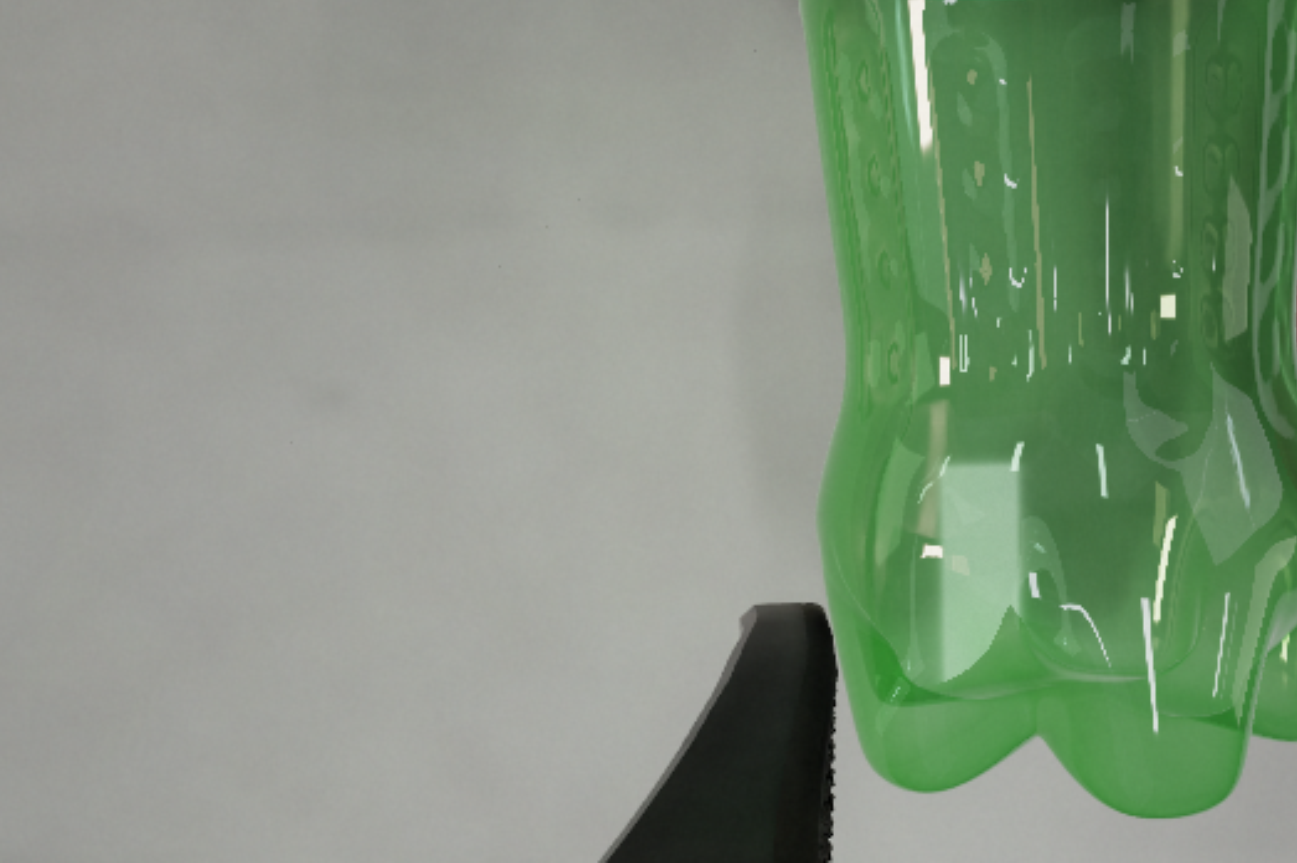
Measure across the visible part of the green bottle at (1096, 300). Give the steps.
Actual span ~ 5.2 cm
Opposite edges: (841, 310), (1296, 293)
Apparent span = sqrt((1296 - 841)**2 + (310 - 293)**2) = 455 px
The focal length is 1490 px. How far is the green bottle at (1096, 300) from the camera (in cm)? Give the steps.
Depth = focal length * actual span / apparent span = 1490 * 5.2 / 455 = 17.0 cm
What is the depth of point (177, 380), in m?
0.205
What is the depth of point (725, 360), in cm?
21.3
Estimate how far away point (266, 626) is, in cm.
20.9
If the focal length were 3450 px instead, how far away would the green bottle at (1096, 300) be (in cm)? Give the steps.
Depth = focal length * actual span / apparent span = 3450 * 5.2 / 455 = 39.4 cm
